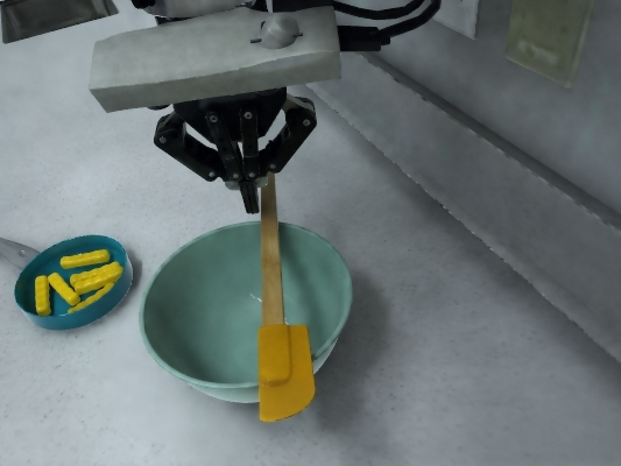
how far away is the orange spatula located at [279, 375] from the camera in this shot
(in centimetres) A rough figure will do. 34 cm
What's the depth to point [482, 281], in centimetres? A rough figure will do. 51 cm
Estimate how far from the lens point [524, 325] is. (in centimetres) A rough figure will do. 47 cm
